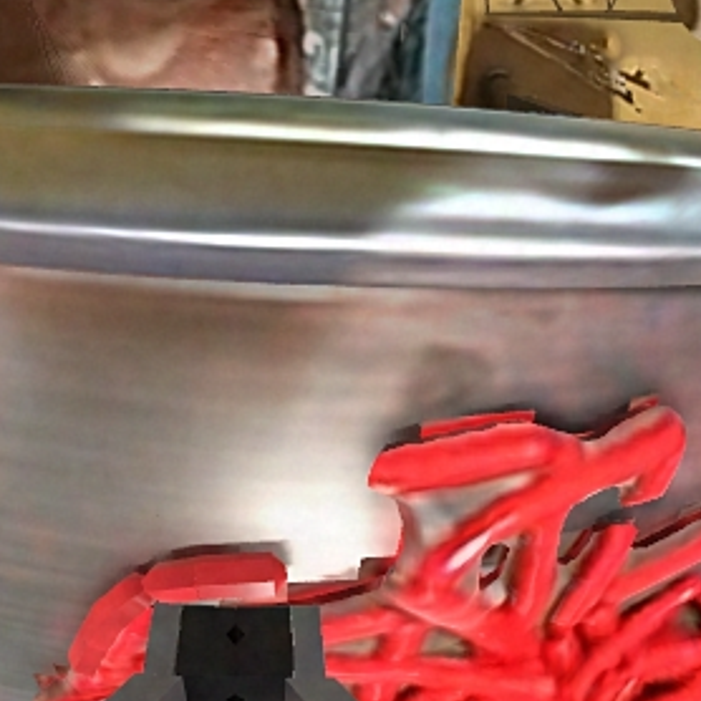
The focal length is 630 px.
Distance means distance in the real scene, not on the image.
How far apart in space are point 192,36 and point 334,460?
0.284 meters

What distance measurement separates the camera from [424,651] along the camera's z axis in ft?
0.775

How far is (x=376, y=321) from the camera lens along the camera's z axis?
0.167 metres

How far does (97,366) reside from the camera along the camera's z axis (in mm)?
163

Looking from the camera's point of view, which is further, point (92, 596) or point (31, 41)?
point (31, 41)

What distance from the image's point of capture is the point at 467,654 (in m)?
0.238

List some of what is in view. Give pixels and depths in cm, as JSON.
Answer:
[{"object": "red sausage string", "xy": [235, 571], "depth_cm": 19.6}]

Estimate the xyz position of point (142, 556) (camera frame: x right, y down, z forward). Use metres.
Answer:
(-0.067, 0.073, 0.203)

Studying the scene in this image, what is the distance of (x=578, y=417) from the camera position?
0.197 m

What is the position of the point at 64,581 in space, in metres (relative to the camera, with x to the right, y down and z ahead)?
(-0.098, 0.090, 0.208)

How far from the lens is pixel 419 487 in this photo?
18.4 centimetres

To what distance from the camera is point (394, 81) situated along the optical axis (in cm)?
37.5

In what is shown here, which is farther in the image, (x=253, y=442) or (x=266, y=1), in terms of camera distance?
(x=266, y=1)

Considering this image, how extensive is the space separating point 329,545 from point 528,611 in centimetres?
8.5

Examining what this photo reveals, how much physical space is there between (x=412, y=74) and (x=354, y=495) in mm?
261

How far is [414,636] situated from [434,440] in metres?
0.093

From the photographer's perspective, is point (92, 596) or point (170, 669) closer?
point (170, 669)

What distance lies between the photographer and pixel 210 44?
13.60 inches
